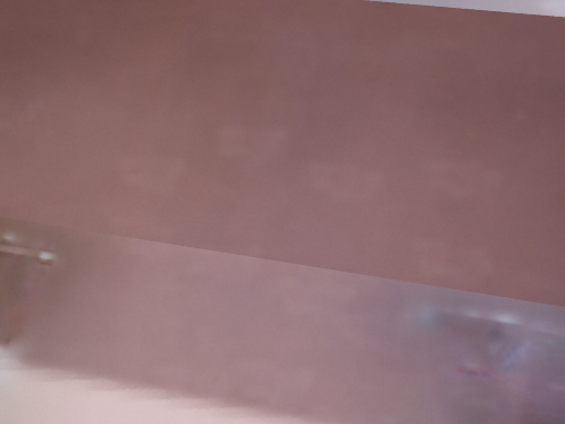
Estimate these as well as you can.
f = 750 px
Work out how far the spot at pixel (466, 272) is from the camera's viewpoint.
(A) 206.4 cm
(B) 102.5 cm
(C) 25.3 cm
(D) 50.9 cm
Answer: B
Tell me how far into the scene the spot at pixel (435, 105) sits, measured from the camera.
(A) 182.9 cm
(B) 69.5 cm
(C) 112.7 cm
Answer: C
The spot at pixel (65, 94) — depth?
(A) 184.4 cm
(B) 272.6 cm
(C) 124.7 cm
(D) 84.4 cm
Answer: C
